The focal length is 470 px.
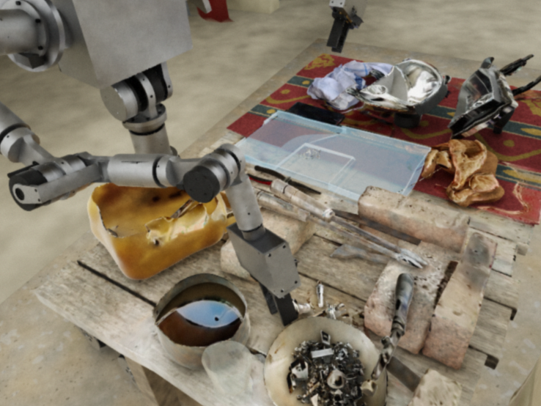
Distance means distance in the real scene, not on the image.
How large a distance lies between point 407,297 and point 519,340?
1.16 metres

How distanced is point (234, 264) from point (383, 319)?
303 millimetres

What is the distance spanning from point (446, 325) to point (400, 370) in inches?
3.82

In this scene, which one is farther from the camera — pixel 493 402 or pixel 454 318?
pixel 493 402

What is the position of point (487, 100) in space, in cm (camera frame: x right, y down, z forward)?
(53.5, -25.3, 114.5)

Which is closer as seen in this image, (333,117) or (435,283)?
(435,283)

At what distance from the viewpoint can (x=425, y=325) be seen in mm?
749

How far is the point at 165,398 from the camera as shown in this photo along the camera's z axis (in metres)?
1.20

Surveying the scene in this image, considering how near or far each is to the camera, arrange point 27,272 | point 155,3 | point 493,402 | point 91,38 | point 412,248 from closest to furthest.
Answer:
point 412,248 → point 91,38 → point 155,3 → point 493,402 → point 27,272

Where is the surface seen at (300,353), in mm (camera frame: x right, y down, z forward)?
(50, 250, 771)

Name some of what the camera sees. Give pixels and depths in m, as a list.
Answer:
- brown rag [465, 157]: 1.098 m
- headlight [405, 88]: 1.343 m
- brick [464, 305]: 0.718 m
- round metal pot [205, 316]: 0.815 m
- dark flat metal bar [363, 220]: 0.942 m

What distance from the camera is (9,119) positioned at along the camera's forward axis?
76.5cm

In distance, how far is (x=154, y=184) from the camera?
2.326 ft

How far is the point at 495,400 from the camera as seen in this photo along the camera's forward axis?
4.910 ft

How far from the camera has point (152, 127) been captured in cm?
125.3

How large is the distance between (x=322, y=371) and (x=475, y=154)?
26.57 inches

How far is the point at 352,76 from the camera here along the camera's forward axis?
1486 millimetres

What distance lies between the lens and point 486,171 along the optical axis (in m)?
1.10
